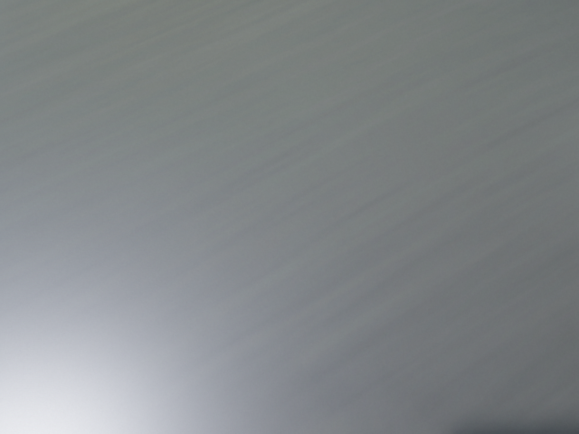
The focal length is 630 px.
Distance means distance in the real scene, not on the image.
Give me the direct distance from pixel <127, 106> to pixel <365, 153>. -> 0.053 metres
How far is pixel <120, 396> from where the picture was taken? -> 0.113 metres
camera to pixel <417, 304> distance pls -> 0.122 metres
how far away is pixel <545, 76> from the camera in this shot -> 0.147 metres
Depth reading at pixel <127, 106>? -> 0.139 metres
From the camera's viewpoint, is pixel <482, 36> closer in than pixel <191, 226>? -> no
quick q: pixel <365, 153> under 0.27 metres from the cam? -> yes
